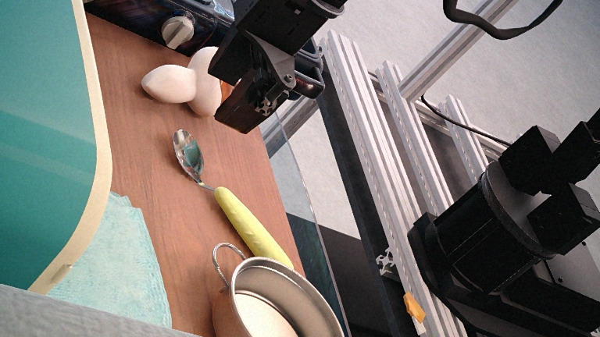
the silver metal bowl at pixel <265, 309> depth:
79.0cm
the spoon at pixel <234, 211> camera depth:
82.6cm
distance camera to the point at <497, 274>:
95.6cm
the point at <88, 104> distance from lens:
52.8cm
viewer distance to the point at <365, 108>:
113.4cm
